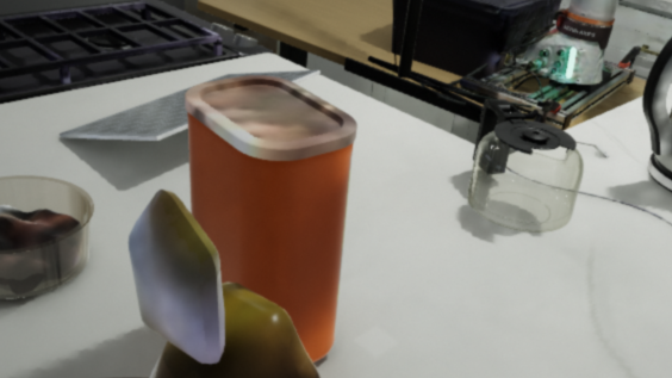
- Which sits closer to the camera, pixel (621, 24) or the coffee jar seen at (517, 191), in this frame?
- The coffee jar seen at (517, 191) sits closer.
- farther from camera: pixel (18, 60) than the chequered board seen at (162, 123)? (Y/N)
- Y
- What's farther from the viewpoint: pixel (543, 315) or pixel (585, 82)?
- The farther one is pixel (585, 82).
